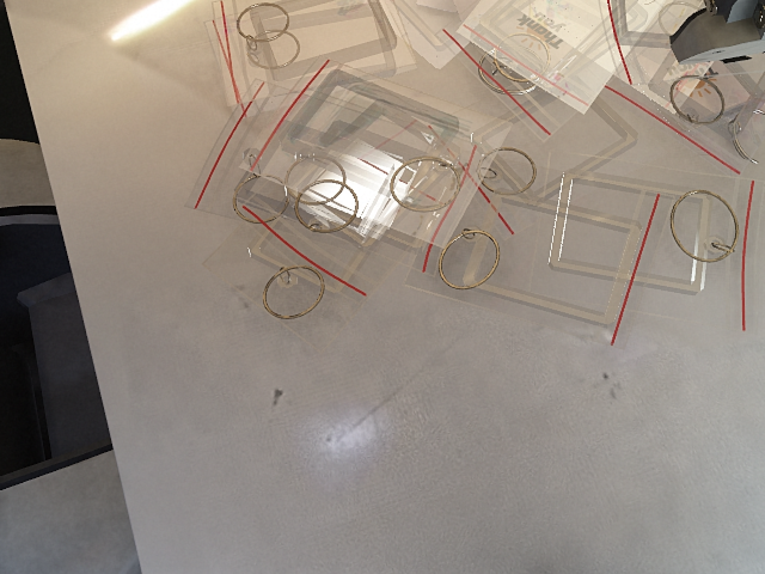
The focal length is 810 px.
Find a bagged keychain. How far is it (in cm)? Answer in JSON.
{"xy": [331, 129], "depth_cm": 32.8}
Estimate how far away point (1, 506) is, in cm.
69.0
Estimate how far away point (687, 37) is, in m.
0.31
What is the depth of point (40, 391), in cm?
99.1
